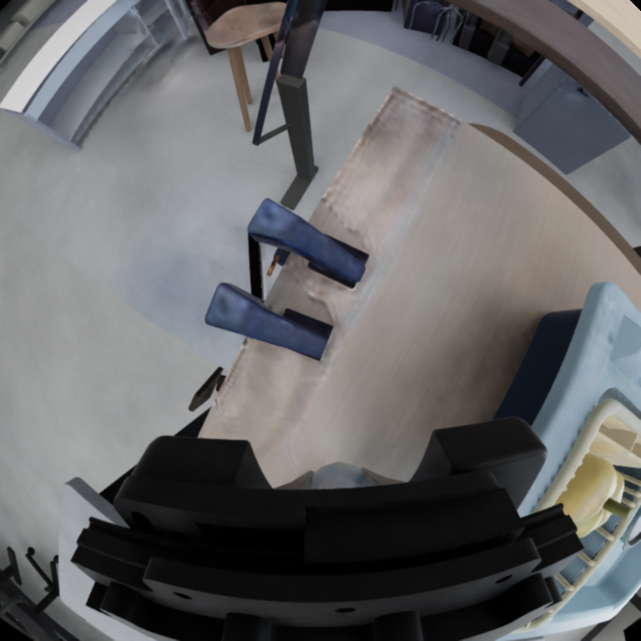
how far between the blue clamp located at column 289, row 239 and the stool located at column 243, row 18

roughly 79.2 centimetres

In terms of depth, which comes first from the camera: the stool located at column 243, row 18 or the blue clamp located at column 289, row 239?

the blue clamp

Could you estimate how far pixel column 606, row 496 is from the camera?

roughly 9.4 centimetres

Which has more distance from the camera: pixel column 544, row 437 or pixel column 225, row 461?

pixel column 544, row 437

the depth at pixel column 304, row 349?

roughly 17.7 centimetres

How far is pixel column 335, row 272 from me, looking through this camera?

roughly 18.0 centimetres

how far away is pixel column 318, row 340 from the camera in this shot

roughly 18.1 centimetres

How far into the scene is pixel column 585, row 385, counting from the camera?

roughly 11.6 centimetres

